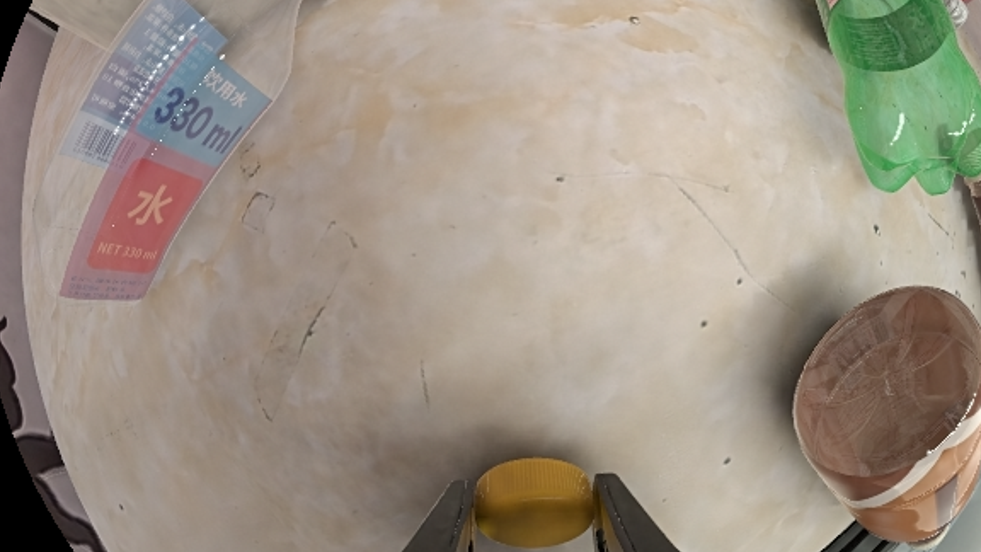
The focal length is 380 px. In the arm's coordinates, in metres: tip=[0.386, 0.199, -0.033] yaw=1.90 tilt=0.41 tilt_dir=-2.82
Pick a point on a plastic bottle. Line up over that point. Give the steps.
Plastic bottle: pixel (123, 212)
Spot straight below the gripper: (532, 475)
Error right in the image: about -0.124 m
Error up in the image: about 0.072 m
Image right, in the arm's axes = (cos(yaw), sin(yaw)) = (cos(1.90), sin(1.90)) = (-0.323, 0.946)
Image up, in the arm's axes = (-sin(yaw), cos(yaw)) = (-0.946, -0.323)
Move = error right * image right + error up * image up = -0.124 * (-0.323, 0.946) + 0.072 * (-0.946, -0.323) = (-0.028, -0.141) m
New position = tip + move = (0.386, 0.199) + (-0.028, -0.141) = (0.358, 0.058) m
Length of the move = sqrt((-0.028)^2 + (-0.141)^2) = 0.144 m
Already lined up (within 0.02 m)? 0.144 >= 0.02, so no
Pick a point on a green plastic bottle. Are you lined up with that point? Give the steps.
Green plastic bottle: pixel (888, 38)
Spot straight below the gripper: (532, 475)
Error right in the image: about 0.114 m
Error up in the image: about 0.127 m
Image right, in the arm's axes = (cos(yaw), sin(yaw)) = (cos(1.90), sin(1.90)) = (-0.323, 0.946)
Image up, in the arm's axes = (-sin(yaw), cos(yaw)) = (-0.946, -0.323)
Move = error right * image right + error up * image up = 0.114 * (-0.323, 0.946) + 0.127 * (-0.946, -0.323) = (-0.157, 0.067) m
New position = tip + move = (0.386, 0.199) + (-0.157, 0.067) = (0.229, 0.266) m
Length of the move = sqrt((-0.157)^2 + 0.067^2) = 0.171 m
Lined up (within 0.02 m)? 0.171 >= 0.02, so no
